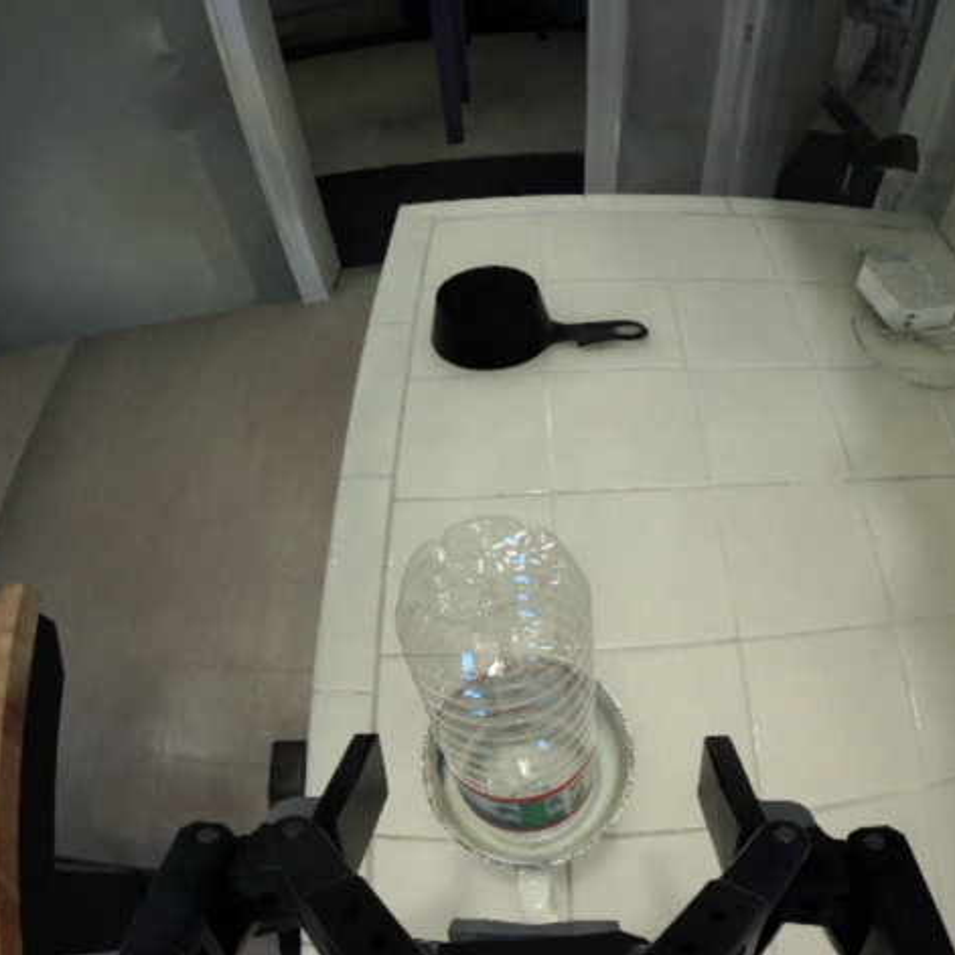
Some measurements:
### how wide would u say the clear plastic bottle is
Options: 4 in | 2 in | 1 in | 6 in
2 in

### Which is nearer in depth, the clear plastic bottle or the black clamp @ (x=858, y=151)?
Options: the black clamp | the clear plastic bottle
the clear plastic bottle

